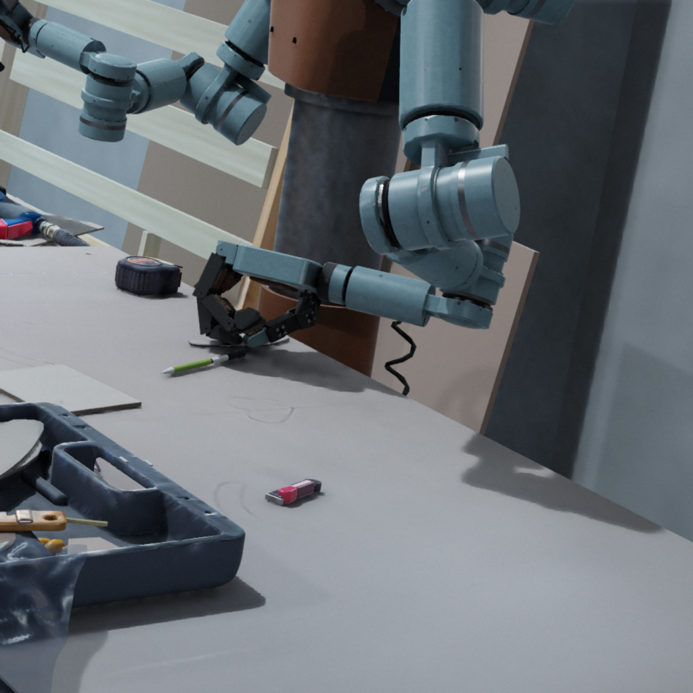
<question>At what distance from the camera does the green pencil at column 171, row 370 appear? Tell me briefly.</question>
<answer>About 188 centimetres from the camera.</answer>
<question>Work out how far the orange box cutter at column 43, row 518 is from the camera's viewpoint. Tell me briefly.</question>
<answer>About 129 centimetres from the camera.</answer>
<question>Compared with the surface at column 381, row 643, is the surface at column 81, row 350 closer to the camera? Answer yes or no.</question>
<answer>no</answer>
<question>At what distance from the camera does the surface at column 546, row 247 appear? Tell me briefly.</question>
<answer>379 centimetres from the camera.</answer>
<question>Kindly provide the distance between the green pencil at column 171, row 370 and the surface at column 543, row 679. Tell me briefly.</question>
<answer>About 71 centimetres.</answer>
<question>How much further from the lens than the surface at column 277, row 247 is the surface at column 681, row 108? Answer in a sentence.</question>
<answer>That's about 121 centimetres.</answer>
<question>Would you say the black measuring tape at column 142, row 270 sits under 90 centimetres away from the camera? Answer yes or no.</question>
<answer>no</answer>
